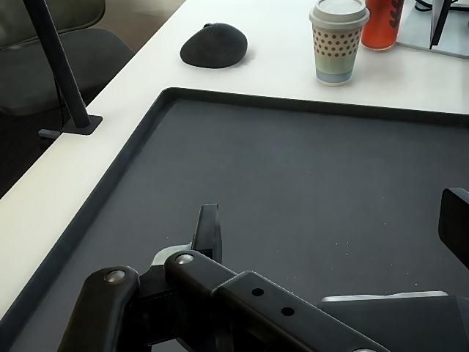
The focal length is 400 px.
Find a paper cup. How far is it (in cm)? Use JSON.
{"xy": [332, 56], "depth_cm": 63.3}
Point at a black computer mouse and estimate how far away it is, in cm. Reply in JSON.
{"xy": [223, 47], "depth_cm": 72.4}
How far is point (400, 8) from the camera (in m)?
0.702
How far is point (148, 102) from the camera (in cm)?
68.1
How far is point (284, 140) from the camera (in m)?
0.577
